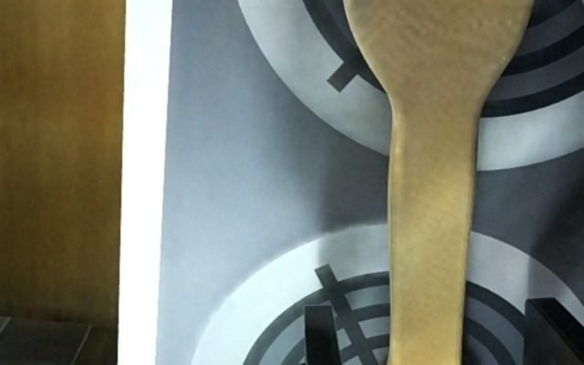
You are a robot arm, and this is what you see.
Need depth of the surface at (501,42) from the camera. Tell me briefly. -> 14.1 cm.
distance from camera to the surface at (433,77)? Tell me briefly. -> About 14.4 cm from the camera.
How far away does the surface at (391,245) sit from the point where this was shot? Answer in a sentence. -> The camera is 16.0 cm from the surface at (391,245).
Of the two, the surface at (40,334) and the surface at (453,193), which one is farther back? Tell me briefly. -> The surface at (40,334), I'd say.
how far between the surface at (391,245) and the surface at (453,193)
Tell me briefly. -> About 2.0 cm.
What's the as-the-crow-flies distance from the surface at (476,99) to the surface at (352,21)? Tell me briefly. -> ~3.2 cm
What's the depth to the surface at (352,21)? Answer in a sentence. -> It's roughly 14.1 cm from the lens.
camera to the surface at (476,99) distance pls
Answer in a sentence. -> I'd estimate 14.5 cm.
